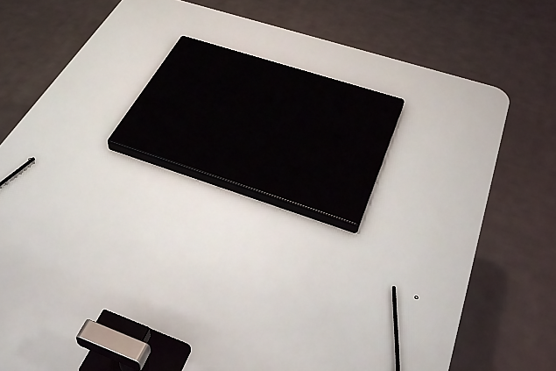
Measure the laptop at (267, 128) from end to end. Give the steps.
Actual size: about 37.8 cm
Opposite edges: (145, 86), (380, 167)
Apparent size = sqrt((380 - 145)^2 + (167 - 86)^2) = 249 px
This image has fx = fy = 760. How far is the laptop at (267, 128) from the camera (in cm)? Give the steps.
Depth = focal length * actual size / apparent size = 760 * 37.8 / 249 = 115.4 cm
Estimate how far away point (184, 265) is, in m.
0.98
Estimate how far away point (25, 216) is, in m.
1.03
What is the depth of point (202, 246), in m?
1.00
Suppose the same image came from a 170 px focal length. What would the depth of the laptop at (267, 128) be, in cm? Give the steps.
Depth = focal length * actual size / apparent size = 170 * 37.8 / 249 = 25.8 cm
